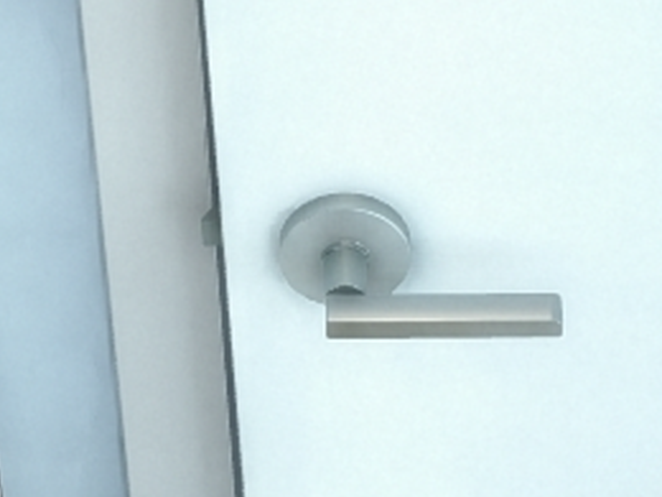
If I'm looking through this camera, how far away is the point at (59, 126)? [m]
approximately 1.95 m
The point at (429, 345) closer than 0.8 m to the lens? Yes or no?
no
Range to the point at (110, 141)? [m]
approximately 1.95 m
